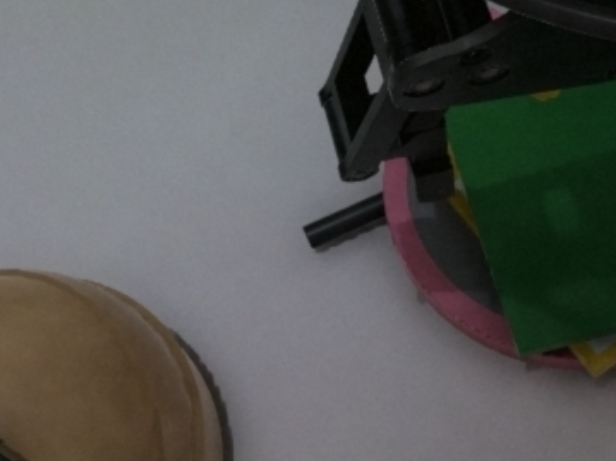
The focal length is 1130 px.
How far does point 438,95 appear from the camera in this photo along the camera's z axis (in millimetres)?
175

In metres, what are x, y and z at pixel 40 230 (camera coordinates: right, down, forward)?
(-0.073, 0.000, 0.309)

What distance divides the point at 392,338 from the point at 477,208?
38 mm

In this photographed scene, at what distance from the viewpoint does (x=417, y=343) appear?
0.277 m

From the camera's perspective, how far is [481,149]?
0.912ft

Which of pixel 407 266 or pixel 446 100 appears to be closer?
pixel 446 100

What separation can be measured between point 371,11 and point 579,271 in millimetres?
106

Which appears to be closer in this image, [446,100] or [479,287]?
[446,100]

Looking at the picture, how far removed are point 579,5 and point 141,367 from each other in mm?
143

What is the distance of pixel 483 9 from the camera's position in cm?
17.2

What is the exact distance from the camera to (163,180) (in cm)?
30.9

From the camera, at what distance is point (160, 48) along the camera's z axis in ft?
1.080

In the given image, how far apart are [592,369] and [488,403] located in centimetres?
2.7

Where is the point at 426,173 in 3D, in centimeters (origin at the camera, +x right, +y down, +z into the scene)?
(2.3, -1.1, 22.0)

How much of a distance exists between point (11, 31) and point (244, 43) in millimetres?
75

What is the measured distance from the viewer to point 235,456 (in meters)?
0.273

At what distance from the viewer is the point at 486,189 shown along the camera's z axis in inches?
10.76

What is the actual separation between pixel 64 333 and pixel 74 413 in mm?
18

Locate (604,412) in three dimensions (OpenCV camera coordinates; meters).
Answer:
(0.067, 0.041, 0.263)

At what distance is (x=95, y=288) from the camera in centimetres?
25.7
